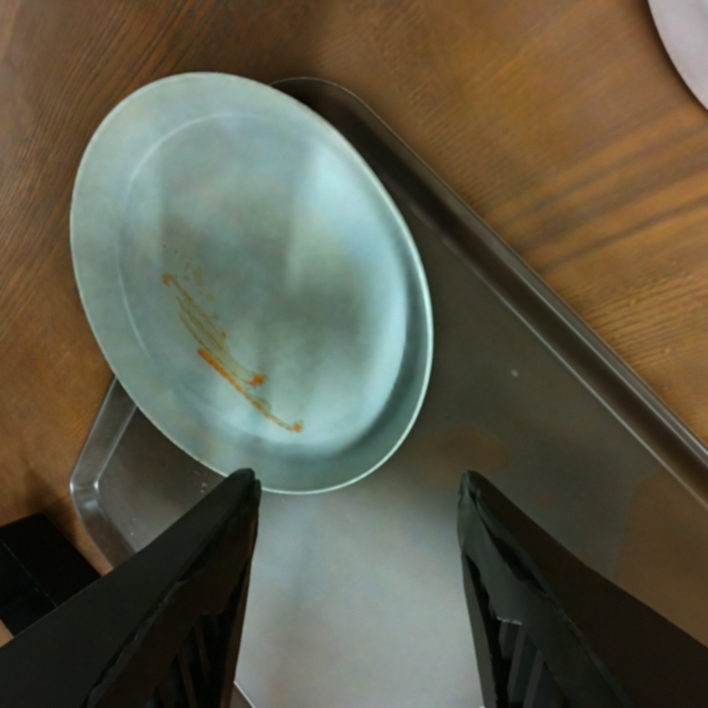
relative position of the surface at x=465, y=191 wrt fingertips in gripper coords
Measure in cm. Leave out the unit. Positive means right and up and forward. Answer: (3.5, 5.0, 9.9)
fingertips to the pale green plate seen at x=216, y=299, forward component along the gripper's pointing direction only? Measure in cm. Leave out the unit. Answer: 12.9
What's the approach-axis offset to the surface at x=634, y=490 from the fingertips? Measure in cm. Leave out the unit. Answer: 5.1
For the next grasp on the pale green plate seen at x=216, y=299, shift left or shift right? Answer: left
